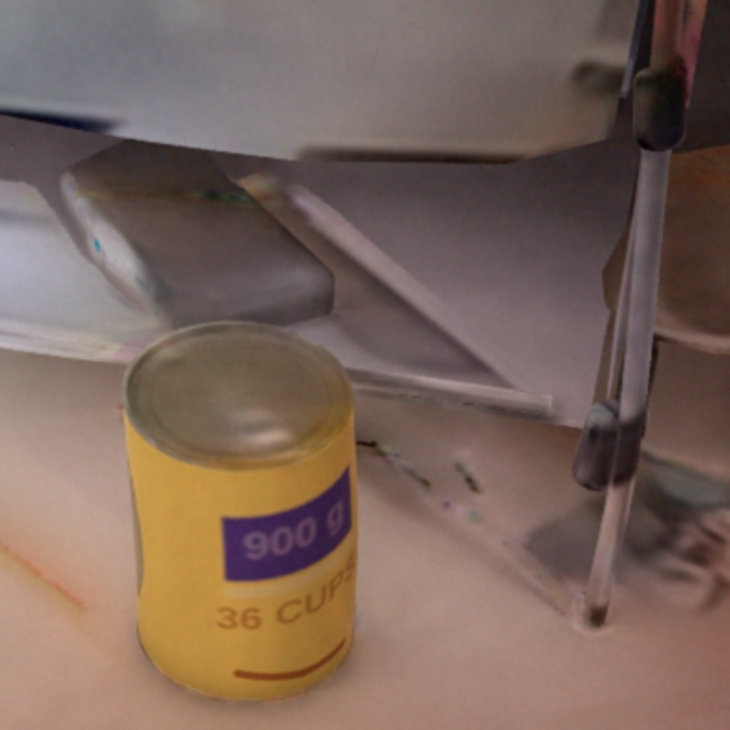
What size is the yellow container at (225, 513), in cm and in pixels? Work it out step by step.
True span ≈ 16.4 cm
Edges: (234, 321), (251, 704)
Apparent span = √((251 − 234)² + (704 − 321)²) = 383 px
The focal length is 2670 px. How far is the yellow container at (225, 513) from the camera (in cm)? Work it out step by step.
Distance from the camera = focal length × true span ÷ apparent span = 2670 × 16.4 ÷ 383 = 114.3 cm
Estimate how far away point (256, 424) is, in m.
1.10
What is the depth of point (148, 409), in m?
1.11
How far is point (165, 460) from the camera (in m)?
1.09
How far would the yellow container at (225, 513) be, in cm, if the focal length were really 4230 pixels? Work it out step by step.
Distance from the camera = focal length × true span ÷ apparent span = 4230 × 16.4 ÷ 383 = 181.1 cm
